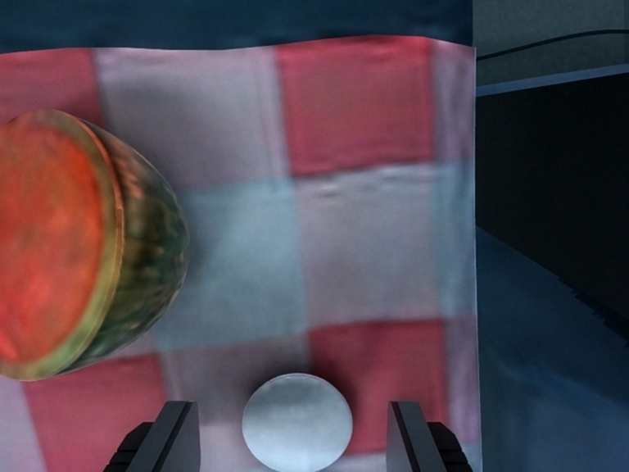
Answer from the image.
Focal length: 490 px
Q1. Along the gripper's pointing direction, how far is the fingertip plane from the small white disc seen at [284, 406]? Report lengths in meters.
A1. For the fingertips to be even with the small white disc seen at [284, 406], the arm must advance 0.008 m.

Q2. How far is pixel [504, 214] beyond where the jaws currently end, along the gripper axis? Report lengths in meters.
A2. Along the gripper's pointing direction, pixel [504, 214] lies ahead of the fingertips by 0.353 m.

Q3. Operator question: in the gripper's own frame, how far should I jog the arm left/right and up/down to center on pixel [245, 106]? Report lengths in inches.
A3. Aligning the claw with pixel [245, 106] in the gripper's frame takes 0.4 in to the left and 3.2 in up.

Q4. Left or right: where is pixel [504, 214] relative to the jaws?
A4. In this image, pixel [504, 214] sits on the gripper's right.

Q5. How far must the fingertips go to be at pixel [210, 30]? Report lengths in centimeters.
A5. The separation between the fingertips and pixel [210, 30] measures 10.2 cm.

